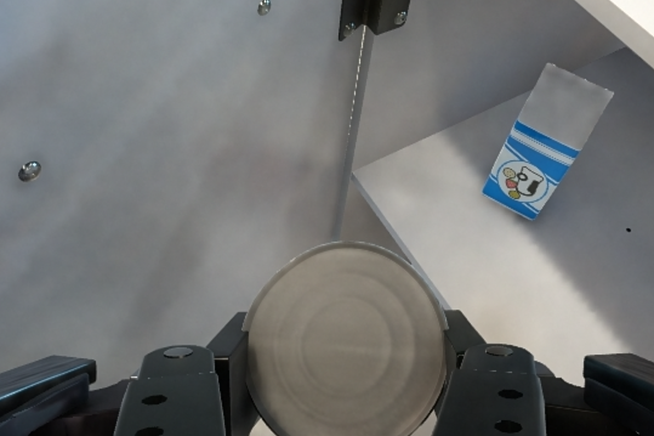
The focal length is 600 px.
(1) Can the hand, opened 7 cm, get around the grey cylinder? Return a boolean.
Solution: true
(2) How far from the camera would you say the grey cylinder is? Use a full sentence.
Solution: By my estimate, the grey cylinder is 12.7 cm from the camera.
